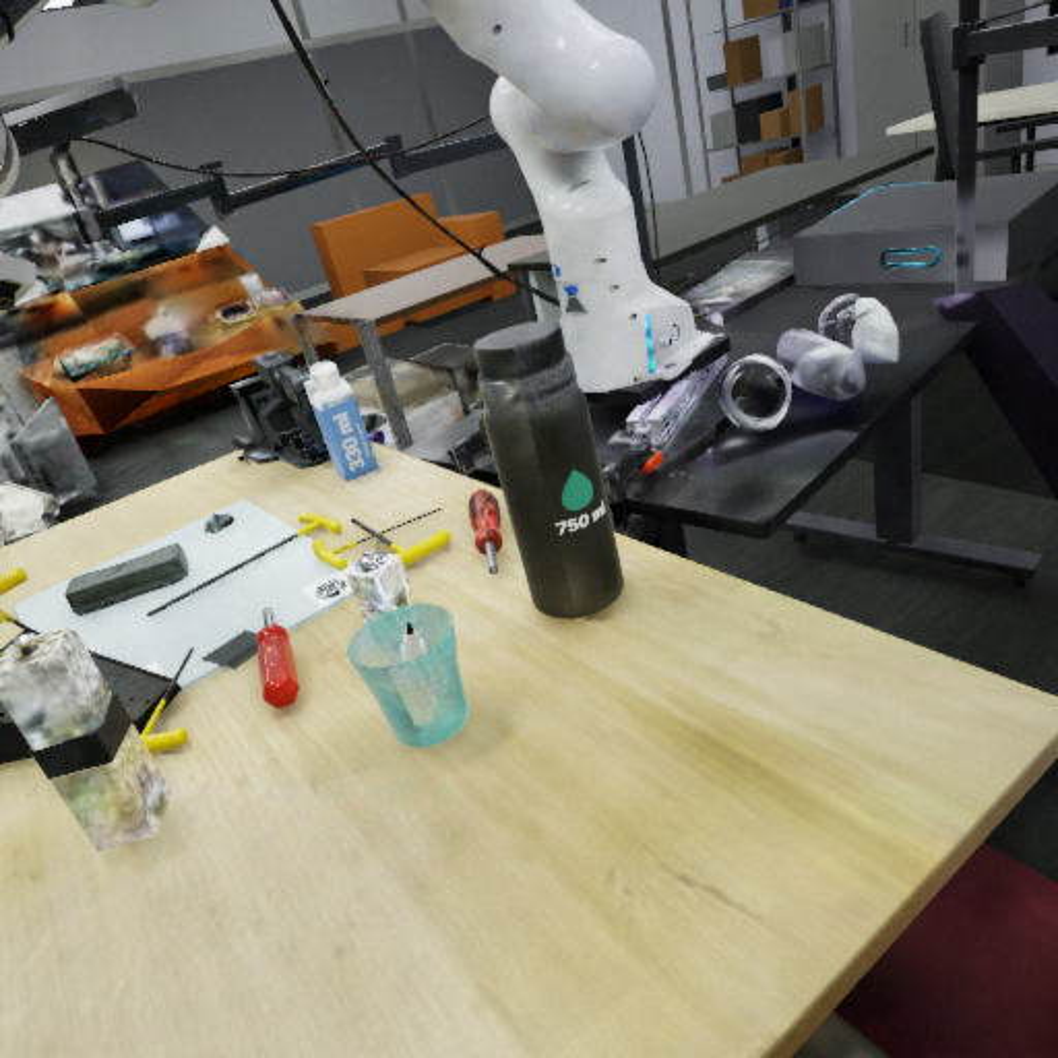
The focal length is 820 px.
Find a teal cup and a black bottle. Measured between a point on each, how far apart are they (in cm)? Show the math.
Teal cup: at (422, 720), depth ≈ 56.7 cm
Black bottle: at (546, 418), depth ≈ 60.5 cm
Difference in the image plane ≈ 23.1 cm
Depth difference = 60.5 - 56.7 = 3.8 cm
Total distance = √(difference in the image plane² + depth difference²) = √(23.1² + 3.8²) = 23.4 cm
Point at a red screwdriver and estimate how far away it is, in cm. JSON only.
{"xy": [277, 656], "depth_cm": 68.9}
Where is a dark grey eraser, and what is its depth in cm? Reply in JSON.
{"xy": [131, 581], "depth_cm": 91.8}
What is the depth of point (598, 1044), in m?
0.375
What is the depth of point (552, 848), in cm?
48.0
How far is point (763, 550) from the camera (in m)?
2.137
